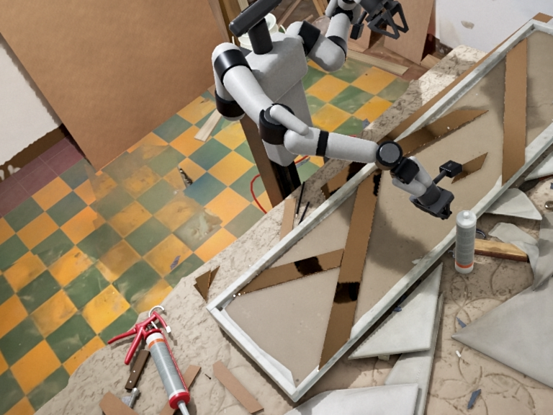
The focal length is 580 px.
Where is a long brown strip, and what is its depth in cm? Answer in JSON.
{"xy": [515, 132], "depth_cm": 175.9}
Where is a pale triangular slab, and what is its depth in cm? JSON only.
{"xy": [396, 339], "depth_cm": 145.3}
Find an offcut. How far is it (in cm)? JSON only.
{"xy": [249, 403], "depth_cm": 147.5}
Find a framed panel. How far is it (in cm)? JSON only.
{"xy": [284, 324], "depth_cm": 152.6}
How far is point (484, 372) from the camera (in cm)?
139.5
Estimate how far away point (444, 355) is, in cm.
144.4
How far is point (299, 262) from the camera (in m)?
1.633
